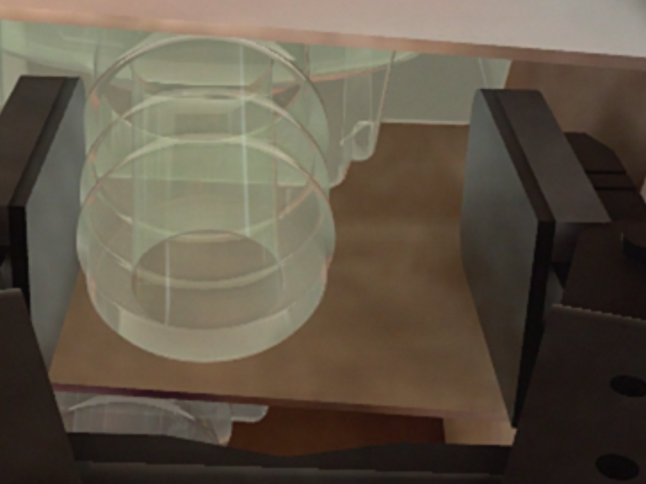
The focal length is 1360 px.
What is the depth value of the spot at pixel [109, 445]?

90 mm

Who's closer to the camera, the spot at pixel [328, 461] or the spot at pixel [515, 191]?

the spot at pixel [328, 461]

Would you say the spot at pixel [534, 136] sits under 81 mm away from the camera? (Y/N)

N

